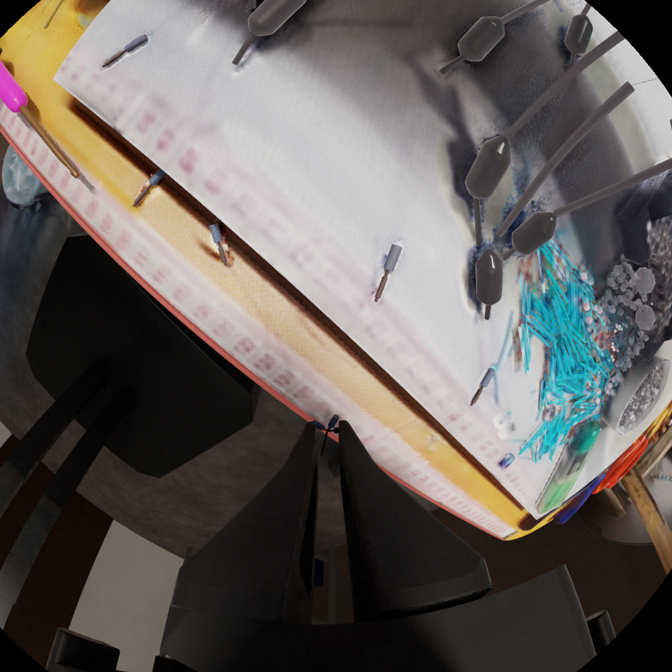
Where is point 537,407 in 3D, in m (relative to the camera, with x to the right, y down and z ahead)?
(0.089, 0.031, 0.108)

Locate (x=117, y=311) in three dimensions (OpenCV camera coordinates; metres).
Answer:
(-0.461, -0.052, 0.504)

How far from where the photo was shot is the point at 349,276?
0.079 metres

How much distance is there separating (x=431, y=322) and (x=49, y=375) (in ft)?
3.317

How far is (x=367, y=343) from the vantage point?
0.292ft

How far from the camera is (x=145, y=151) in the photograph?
58 millimetres

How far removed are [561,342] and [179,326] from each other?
596mm

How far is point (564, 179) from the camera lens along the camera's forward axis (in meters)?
0.066

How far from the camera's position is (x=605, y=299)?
8.1 cm

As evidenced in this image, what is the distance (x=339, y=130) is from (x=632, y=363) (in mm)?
174

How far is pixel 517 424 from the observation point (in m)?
0.112

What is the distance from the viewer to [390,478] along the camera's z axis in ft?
0.218

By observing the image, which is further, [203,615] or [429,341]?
[429,341]

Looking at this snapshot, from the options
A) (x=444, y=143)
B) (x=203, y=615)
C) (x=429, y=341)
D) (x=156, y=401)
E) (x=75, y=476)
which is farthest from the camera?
(x=156, y=401)

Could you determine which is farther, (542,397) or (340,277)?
(542,397)

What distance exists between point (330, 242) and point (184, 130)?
0.168ft

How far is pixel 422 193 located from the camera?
2.72 inches
